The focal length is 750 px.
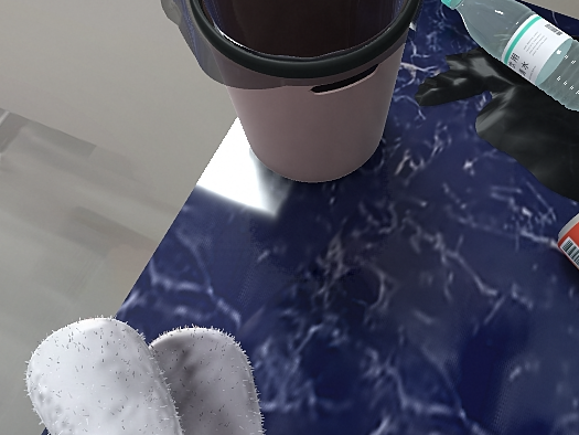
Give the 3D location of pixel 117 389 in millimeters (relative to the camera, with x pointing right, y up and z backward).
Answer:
(-132, -131, -579)

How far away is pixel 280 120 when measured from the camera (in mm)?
695

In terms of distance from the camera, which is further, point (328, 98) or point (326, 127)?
point (326, 127)

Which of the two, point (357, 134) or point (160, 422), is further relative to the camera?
point (357, 134)

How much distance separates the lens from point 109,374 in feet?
1.92

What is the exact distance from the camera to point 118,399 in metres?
0.57

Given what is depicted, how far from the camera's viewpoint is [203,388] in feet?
2.08

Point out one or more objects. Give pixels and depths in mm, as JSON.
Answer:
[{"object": "small mauve trash bin", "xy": [276, 1], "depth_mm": 764}, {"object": "grey plush bunny", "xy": [121, 407], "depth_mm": 571}]

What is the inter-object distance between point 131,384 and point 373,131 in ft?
1.15

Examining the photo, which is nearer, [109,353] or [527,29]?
[109,353]

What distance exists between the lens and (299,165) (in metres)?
0.78

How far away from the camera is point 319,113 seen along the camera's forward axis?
26.50 inches

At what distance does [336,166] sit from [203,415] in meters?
0.30

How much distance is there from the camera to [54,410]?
57.9 cm

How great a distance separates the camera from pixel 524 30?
81.0 cm

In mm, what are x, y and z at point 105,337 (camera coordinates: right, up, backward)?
(-148, -96, -607)

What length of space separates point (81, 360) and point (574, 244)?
0.47m
